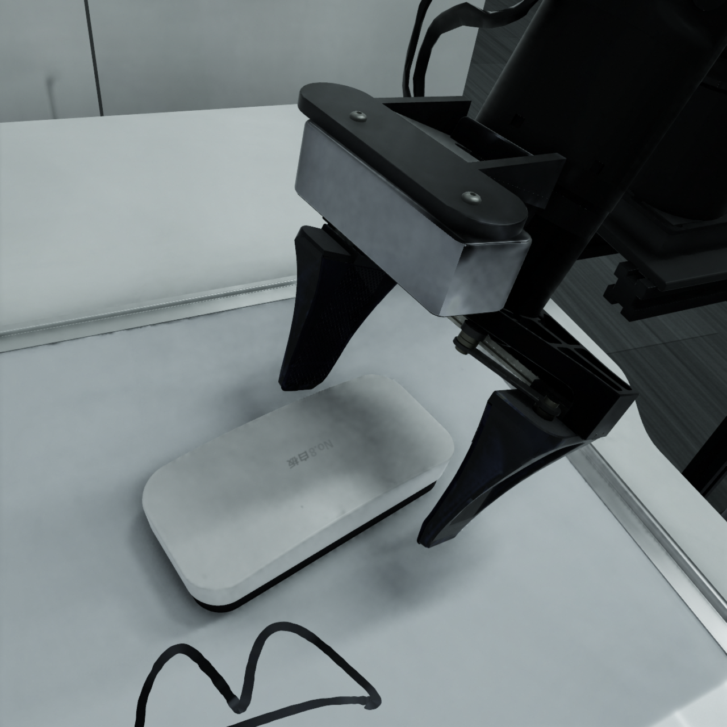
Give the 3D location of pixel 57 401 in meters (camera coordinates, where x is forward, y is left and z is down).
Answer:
(0.310, 0.144, 0.018)

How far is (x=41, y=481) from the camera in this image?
278mm

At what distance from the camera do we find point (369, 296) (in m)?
0.292

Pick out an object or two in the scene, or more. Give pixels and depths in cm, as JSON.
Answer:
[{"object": "white eraser", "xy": [237, 522], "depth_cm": 24.5}]

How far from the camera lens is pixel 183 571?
0.233m

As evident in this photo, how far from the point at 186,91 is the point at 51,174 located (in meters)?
0.178

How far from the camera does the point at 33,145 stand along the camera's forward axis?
1.638 feet

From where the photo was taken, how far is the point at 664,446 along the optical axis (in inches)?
55.31

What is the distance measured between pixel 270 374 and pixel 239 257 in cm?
12.5

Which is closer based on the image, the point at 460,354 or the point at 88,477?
the point at 88,477

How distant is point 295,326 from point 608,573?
0.564 ft

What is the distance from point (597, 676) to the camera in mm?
251

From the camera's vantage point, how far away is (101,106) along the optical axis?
0.577 m

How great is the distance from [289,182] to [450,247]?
15.26 inches

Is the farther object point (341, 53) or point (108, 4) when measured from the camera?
point (341, 53)

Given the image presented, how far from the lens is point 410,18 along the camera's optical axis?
639 millimetres

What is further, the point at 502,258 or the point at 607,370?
the point at 607,370

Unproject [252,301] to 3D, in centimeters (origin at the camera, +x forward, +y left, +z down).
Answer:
(38.0, 6.4, -3.6)
